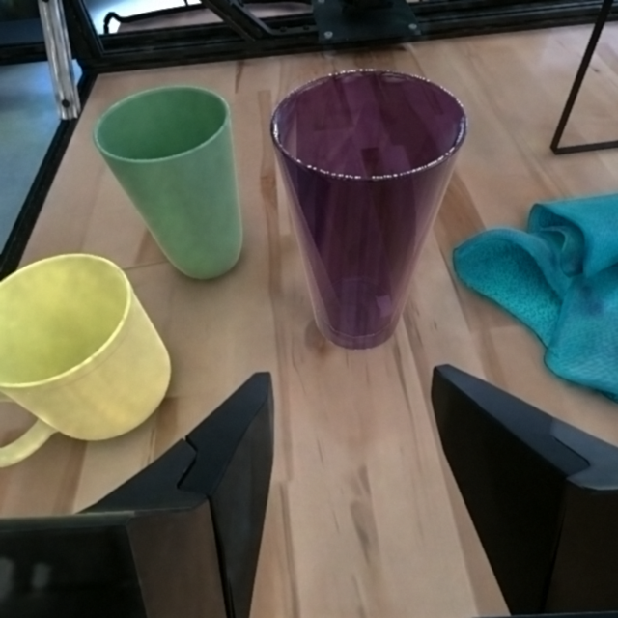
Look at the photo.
**Using depth, how far is the green cup at <160, 129> from the yellow mug at <109, 373>?**
185 mm

**the depth at the green cup at <160, 129>?**
319 mm

**I need to know which of the purple cup at <361, 134> and pixel <451, 405> is farther from the camera.**
the purple cup at <361, 134>

**does the yellow mug at <109, 373> sit closer to the lens than pixel <76, 476> does
Write 1 for yes and 0 for no.**
1

**depth of pixel <84, 440>**
286 mm

**Depth of pixel <221, 330> from the viewer?**
331 mm

**How far off is pixel <436, 301> from whoever took this picture?**
335 mm

